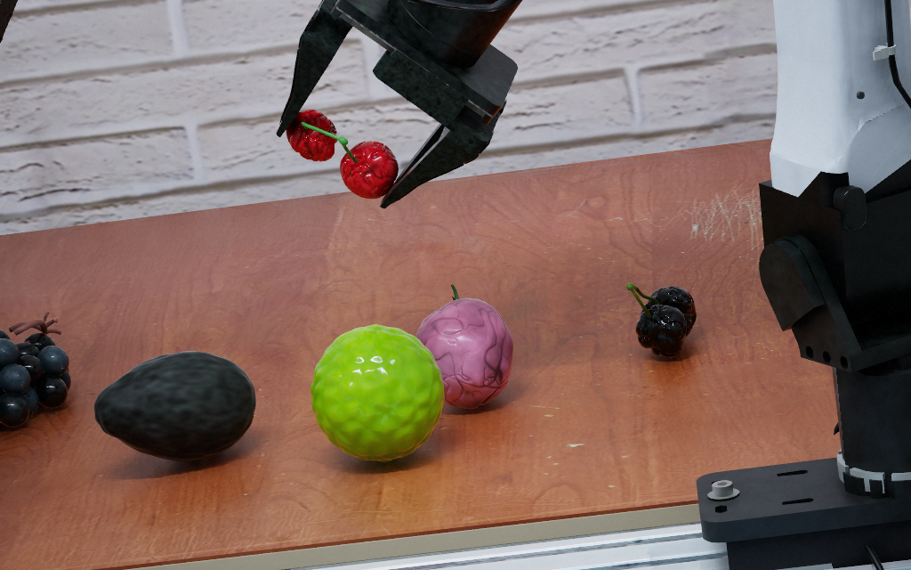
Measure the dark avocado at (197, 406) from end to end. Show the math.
Real span ≈ 8.8 cm
Edges: (94, 406), (255, 406)
Apparent span = 255 - 94 = 161 px
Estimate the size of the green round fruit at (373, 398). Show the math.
Real span ≈ 7.1 cm
Edges: (344, 452), (410, 333)
Apparent span = √((410 - 344)² + (452 - 333)²) = 136 px
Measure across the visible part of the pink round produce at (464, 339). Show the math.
Real span ≈ 5.8 cm
Edges: (448, 302), (491, 399)
Apparent span = √((491 - 448)² + (399 - 302)²) = 106 px
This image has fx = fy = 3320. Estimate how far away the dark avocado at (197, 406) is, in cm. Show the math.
Depth = focal length · real span / apparent span = 3320 · 8.8 / 161 = 181.5 cm
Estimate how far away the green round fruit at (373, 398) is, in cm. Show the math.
Depth = focal length · real span / apparent span = 3320 · 7.1 / 136 = 173.3 cm
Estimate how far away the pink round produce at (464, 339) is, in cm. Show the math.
Depth = focal length · real span / apparent span = 3320 · 5.8 / 106 = 181.7 cm
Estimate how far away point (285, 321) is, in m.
2.03
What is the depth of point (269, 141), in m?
2.32
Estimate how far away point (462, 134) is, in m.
1.74
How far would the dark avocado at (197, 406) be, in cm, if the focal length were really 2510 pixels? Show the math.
Depth = focal length · real span / apparent span = 2510 · 8.8 / 161 = 137.2 cm
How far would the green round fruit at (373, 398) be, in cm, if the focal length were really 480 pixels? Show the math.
Depth = focal length · real span / apparent span = 480 · 7.1 / 136 = 25.1 cm
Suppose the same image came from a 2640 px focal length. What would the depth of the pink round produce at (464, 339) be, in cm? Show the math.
Depth = focal length · real span / apparent span = 2640 · 5.8 / 106 = 144.5 cm
